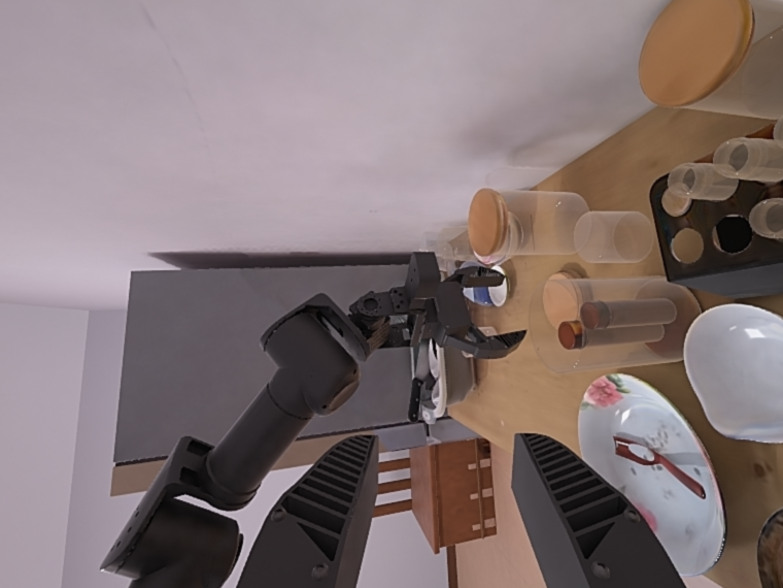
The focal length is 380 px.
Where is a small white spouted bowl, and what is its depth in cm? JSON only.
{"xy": [738, 355], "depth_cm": 37.0}
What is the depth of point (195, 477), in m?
0.473
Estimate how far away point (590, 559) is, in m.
0.093
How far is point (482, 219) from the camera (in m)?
0.569
